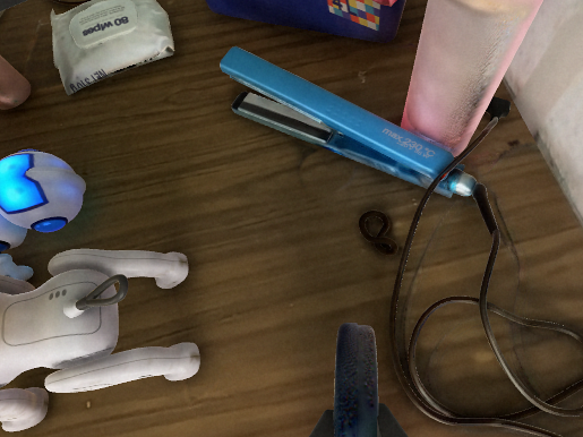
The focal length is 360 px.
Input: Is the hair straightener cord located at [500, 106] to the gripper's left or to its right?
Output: Right, no doubt.
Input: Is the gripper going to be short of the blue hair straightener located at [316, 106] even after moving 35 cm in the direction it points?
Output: no
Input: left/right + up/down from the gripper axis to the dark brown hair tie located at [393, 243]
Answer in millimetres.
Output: To center the dark brown hair tie located at [393, 243] on the tool axis, the gripper moves 39 mm right and 21 mm down.
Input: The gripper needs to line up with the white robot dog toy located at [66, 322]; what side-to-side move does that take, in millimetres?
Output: It comes to 183 mm left.
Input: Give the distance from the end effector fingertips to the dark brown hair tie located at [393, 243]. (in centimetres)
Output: The fingertips are 24 cm from the dark brown hair tie located at [393, 243].
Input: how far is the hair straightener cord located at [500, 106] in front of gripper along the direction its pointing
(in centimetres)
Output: That'd be 32 cm.
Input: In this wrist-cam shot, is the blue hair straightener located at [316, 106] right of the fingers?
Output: no
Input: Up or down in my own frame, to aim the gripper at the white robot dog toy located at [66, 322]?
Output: In the gripper's own frame, the vertical direction toward the white robot dog toy located at [66, 322] is down.
